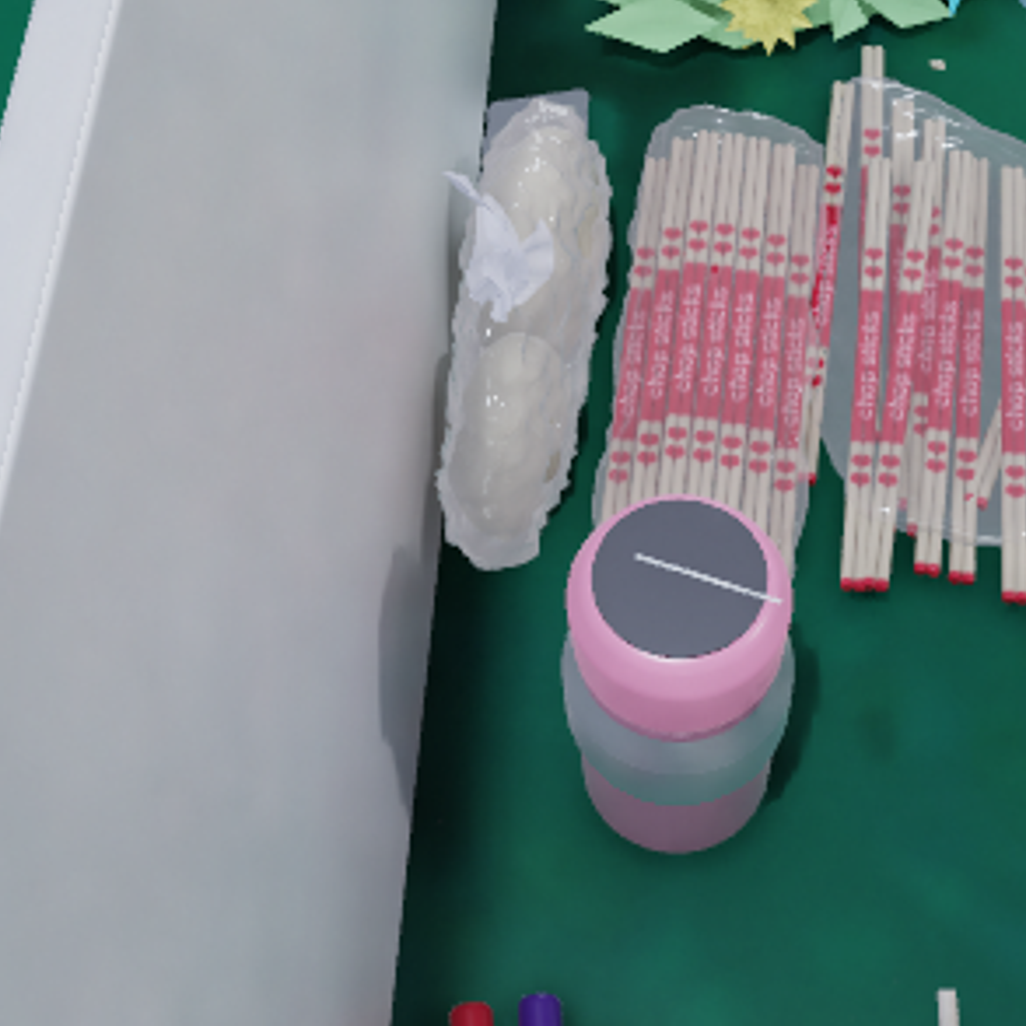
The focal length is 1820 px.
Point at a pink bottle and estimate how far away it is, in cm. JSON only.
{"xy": [667, 611], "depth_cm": 49.7}
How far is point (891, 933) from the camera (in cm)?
60.3
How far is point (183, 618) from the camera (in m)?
0.335
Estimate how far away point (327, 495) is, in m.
0.464
